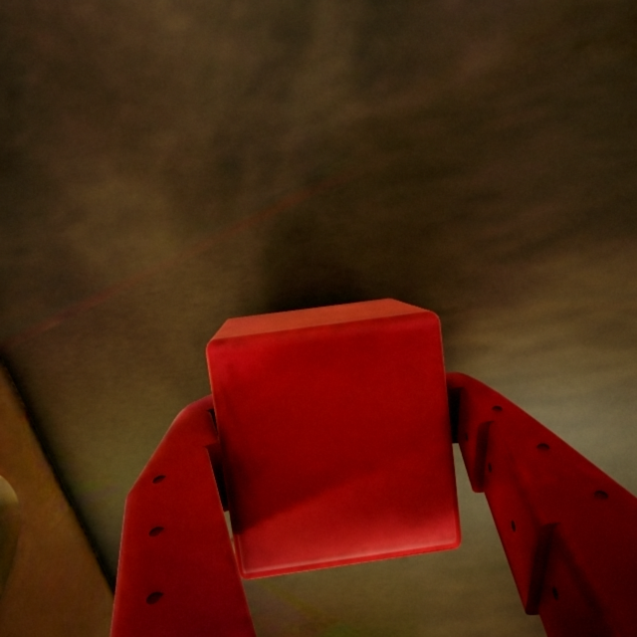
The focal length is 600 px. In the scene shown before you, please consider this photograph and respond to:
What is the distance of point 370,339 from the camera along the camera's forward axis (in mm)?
89

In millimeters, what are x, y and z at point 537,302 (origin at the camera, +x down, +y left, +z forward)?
(-4, -49, 133)

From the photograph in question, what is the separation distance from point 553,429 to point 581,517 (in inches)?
2.98

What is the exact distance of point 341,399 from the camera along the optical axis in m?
0.090

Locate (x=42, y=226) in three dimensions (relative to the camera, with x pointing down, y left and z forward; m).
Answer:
(-0.022, 0.067, 0.144)

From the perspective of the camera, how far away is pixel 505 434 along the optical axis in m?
0.083

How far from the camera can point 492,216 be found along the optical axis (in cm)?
13.0

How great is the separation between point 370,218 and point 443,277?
21mm

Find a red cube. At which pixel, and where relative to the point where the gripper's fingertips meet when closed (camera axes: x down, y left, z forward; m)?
(373, 443), offset (0.006, -0.004, -0.017)

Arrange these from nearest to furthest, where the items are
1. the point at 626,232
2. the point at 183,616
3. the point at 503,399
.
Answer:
1. the point at 183,616
2. the point at 503,399
3. the point at 626,232

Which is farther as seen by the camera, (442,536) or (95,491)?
(95,491)

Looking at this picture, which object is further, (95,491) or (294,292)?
(95,491)

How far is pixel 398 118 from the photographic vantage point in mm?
127

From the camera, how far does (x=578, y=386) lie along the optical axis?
137 millimetres

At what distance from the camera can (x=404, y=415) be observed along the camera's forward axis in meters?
0.091

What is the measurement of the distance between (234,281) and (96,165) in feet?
0.136

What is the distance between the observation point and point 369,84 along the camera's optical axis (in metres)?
0.126

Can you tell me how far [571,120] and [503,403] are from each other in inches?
2.67
